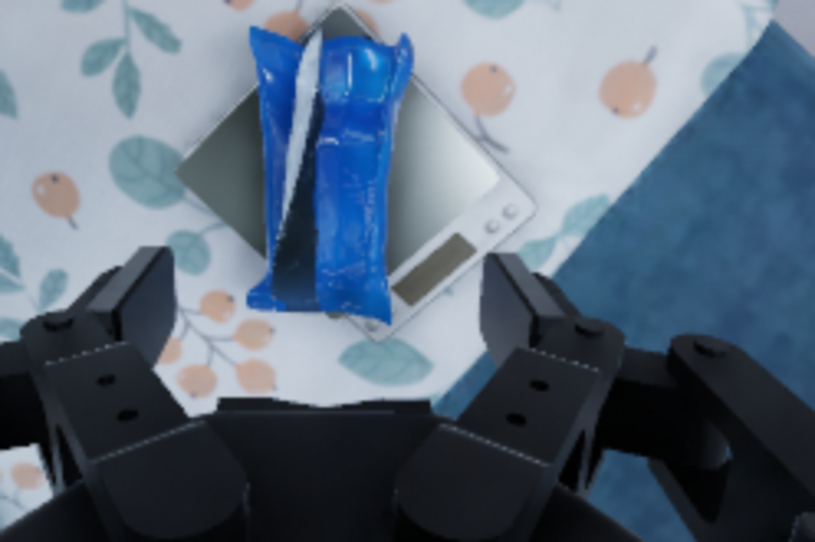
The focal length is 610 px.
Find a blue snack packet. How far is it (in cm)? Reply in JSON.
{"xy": [330, 175], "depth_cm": 23.3}
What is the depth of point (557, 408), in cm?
7.7
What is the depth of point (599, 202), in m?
0.28
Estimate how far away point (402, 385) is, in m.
0.31
